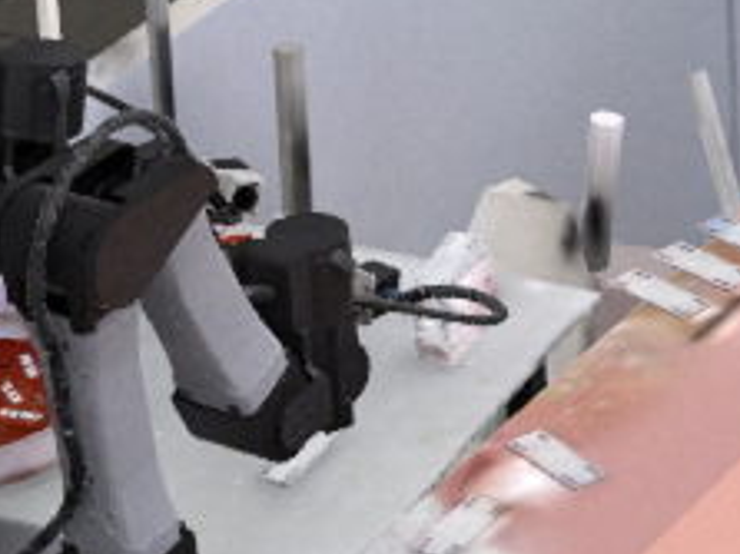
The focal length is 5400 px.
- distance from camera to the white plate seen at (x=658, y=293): 3.61 m.
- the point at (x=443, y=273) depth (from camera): 3.95 m.
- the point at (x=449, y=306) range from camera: 3.94 m.
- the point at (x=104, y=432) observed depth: 3.38 m.
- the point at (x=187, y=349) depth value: 3.46 m.
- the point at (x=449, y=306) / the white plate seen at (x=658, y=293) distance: 0.35 m.
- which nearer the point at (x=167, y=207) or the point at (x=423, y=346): The point at (x=167, y=207).
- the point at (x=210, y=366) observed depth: 3.46 m.
